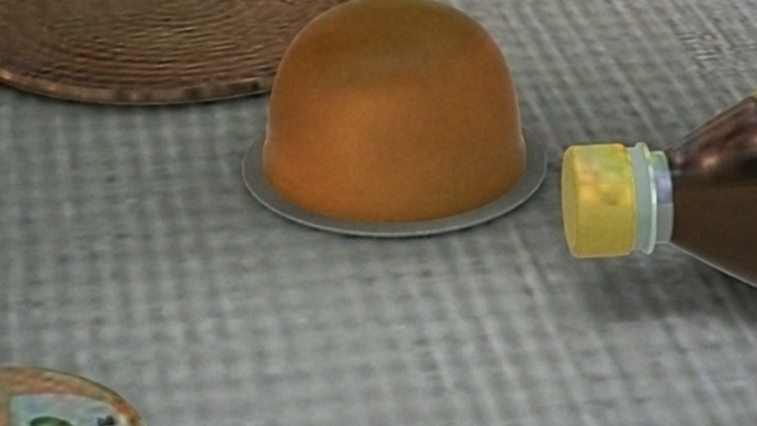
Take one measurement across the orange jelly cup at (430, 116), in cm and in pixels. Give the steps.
Real size ≈ 7.4 cm
Endpoints: (267, 116), (519, 116)
Size in the image = 519 − 267 = 252 px
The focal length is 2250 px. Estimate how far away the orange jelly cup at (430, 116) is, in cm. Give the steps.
Distance from the camera = focal length × real size / size in the image = 2250 × 7.4 / 252 = 66.1 cm
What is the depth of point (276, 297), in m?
0.608
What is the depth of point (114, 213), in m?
0.652
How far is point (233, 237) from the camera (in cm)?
63.9
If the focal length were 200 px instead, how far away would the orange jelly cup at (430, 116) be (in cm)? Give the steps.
Distance from the camera = focal length × real size / size in the image = 200 × 7.4 / 252 = 5.9 cm
